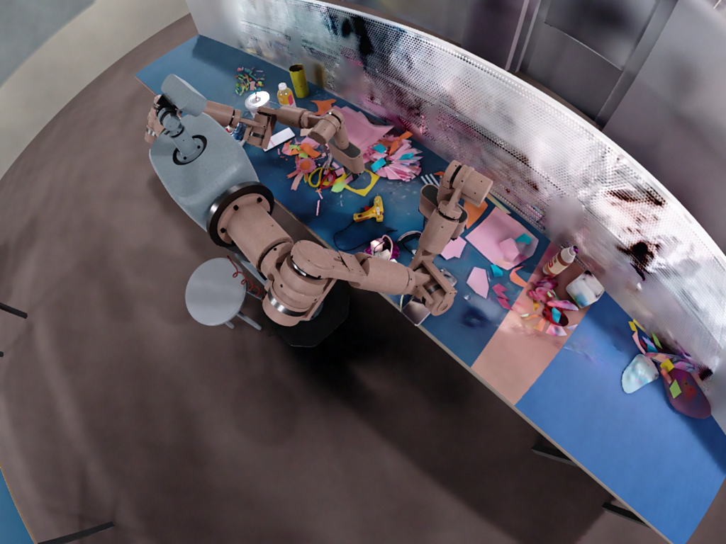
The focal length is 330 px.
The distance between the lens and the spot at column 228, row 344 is 1.77m.
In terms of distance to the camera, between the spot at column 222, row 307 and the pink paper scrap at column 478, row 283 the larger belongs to the spot at column 222, row 307.
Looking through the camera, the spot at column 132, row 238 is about 2.09m away.
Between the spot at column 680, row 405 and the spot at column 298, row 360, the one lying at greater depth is the spot at column 298, row 360.
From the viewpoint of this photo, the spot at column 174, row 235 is 2.07m away.
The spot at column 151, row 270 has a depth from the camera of 1.98m.
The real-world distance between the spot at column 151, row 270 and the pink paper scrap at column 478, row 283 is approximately 2.09m.
